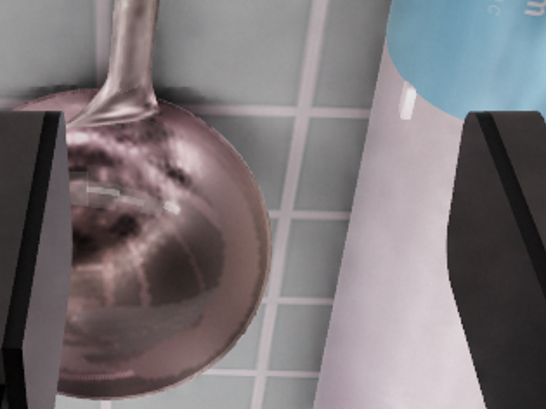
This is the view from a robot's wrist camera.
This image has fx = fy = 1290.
camera-to-silver ladle at column 163, row 186 distance: 12 in.
measured depth of the surface at column 227, row 370: 15 in.
the surface at column 377, row 18 distance to camera: 11 in.
closest to lens, the surface at column 281, row 278 or the surface at column 248, row 191: The surface at column 248, row 191.
the silver ladle at column 163, row 186 ↔ the surface at column 248, row 191 distance: 1 in.
est. distance the surface at column 319, row 28 to the surface at column 281, row 278: 4 in.
